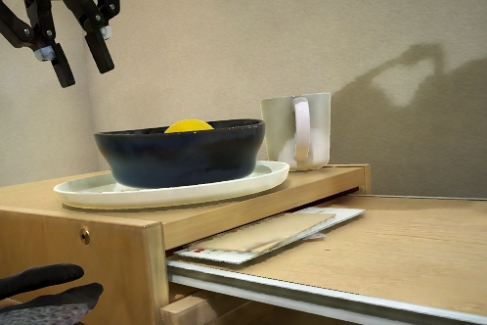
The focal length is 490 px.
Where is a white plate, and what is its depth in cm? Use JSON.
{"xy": [73, 195], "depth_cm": 47.1}
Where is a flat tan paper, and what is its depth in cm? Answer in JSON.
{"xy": [244, 239], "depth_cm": 41.4}
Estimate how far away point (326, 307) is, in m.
0.306
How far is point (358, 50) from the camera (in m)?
0.733
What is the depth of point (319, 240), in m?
0.429
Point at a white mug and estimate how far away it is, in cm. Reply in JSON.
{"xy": [292, 138], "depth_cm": 62.1}
